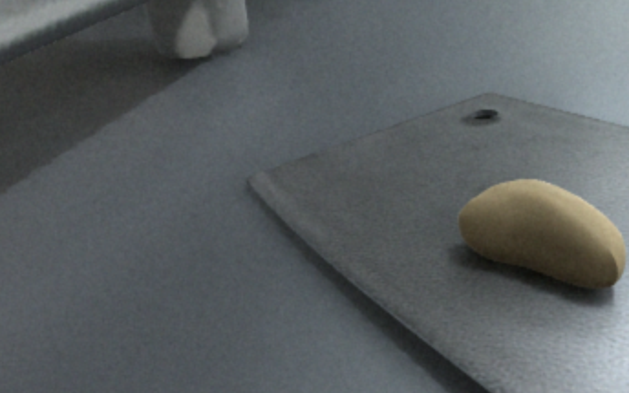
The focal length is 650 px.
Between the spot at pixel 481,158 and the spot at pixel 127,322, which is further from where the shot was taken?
the spot at pixel 481,158
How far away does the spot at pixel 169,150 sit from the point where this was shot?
about 21.3 centimetres
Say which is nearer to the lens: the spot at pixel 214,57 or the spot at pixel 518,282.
the spot at pixel 518,282
